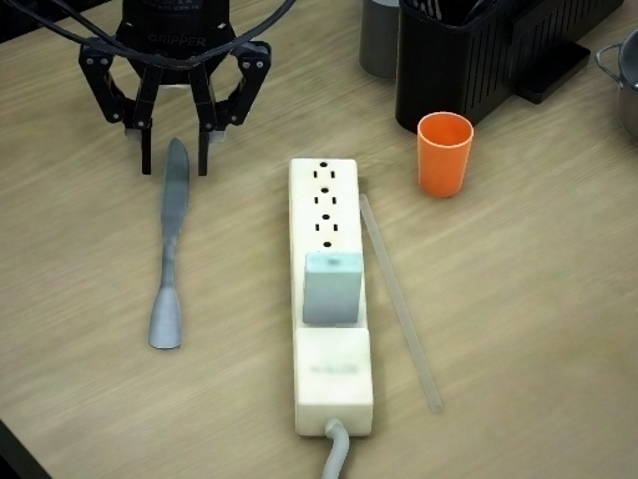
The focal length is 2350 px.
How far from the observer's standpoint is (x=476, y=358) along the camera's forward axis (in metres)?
1.596

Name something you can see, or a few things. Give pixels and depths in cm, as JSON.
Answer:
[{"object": "white power strip cord", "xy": [338, 453], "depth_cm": 150.1}, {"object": "plug adapter", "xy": [340, 297], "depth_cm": 156.0}, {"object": "silver utensil", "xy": [178, 191], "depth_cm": 170.8}, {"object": "small orange cup", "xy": [454, 132], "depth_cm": 171.7}, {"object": "thin translucent strip", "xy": [435, 408], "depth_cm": 155.8}]

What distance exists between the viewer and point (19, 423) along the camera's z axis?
1533mm

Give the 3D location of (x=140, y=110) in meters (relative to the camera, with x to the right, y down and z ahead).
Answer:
(-0.127, -0.092, 1.673)

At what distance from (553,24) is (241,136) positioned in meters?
0.260

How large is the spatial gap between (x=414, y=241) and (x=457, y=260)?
1.41 inches

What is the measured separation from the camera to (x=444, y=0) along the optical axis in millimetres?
1770

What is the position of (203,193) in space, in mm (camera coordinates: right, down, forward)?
(-84, -33, 1712)

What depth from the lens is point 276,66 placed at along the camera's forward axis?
6.002 feet

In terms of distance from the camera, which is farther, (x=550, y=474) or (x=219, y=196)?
(x=219, y=196)

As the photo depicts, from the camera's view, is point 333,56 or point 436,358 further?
point 333,56

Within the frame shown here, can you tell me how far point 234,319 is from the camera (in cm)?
161.4

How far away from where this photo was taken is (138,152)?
174.4cm

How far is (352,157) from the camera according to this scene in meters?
1.750

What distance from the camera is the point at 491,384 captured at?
5.176 feet

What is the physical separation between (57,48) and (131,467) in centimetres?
44.9

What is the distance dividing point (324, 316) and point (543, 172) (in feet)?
0.852
